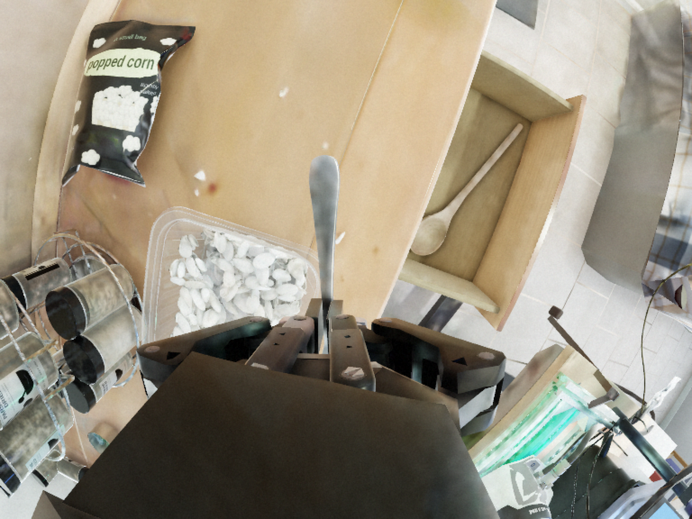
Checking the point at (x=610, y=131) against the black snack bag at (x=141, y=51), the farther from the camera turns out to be the point at (x=610, y=131).
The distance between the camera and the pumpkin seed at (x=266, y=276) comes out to 24.2 centimeters.
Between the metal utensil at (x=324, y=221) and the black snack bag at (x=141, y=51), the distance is 24.1 centimeters.
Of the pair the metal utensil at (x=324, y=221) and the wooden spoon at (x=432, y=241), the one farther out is the wooden spoon.
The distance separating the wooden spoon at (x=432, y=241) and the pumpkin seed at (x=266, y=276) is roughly 35.6 centimeters.
